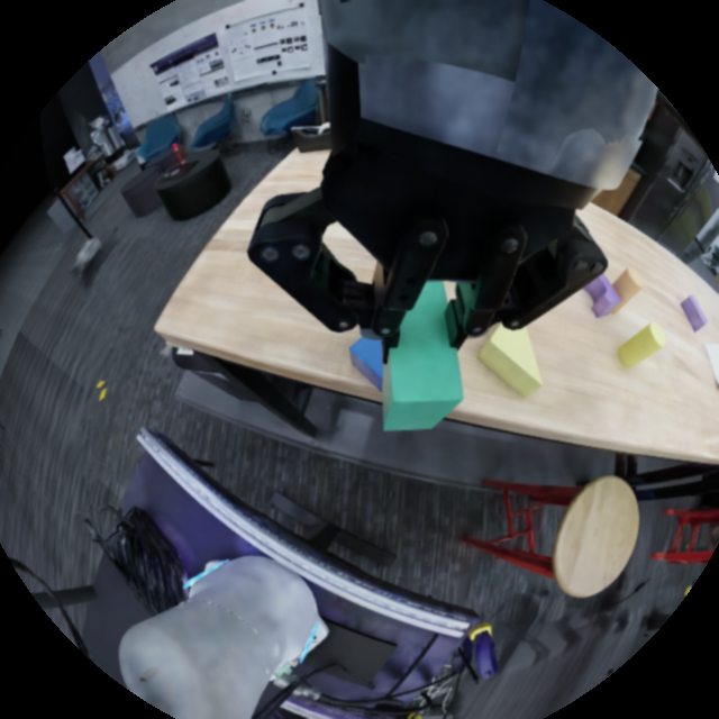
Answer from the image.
Q1. What depth does the camera see the purple notched block @ column 599, row 292 at?
A1. 30.4 cm

Q2. What's farther from the viewpoint: the black tape dispenser @ column 305, row 140 or the tan cylinder @ column 624, row 284?
A2. The black tape dispenser

Q3. What distance is there between the stool @ column 594, row 519 and the purple notched block @ column 599, row 292?
A3. 56.1 cm

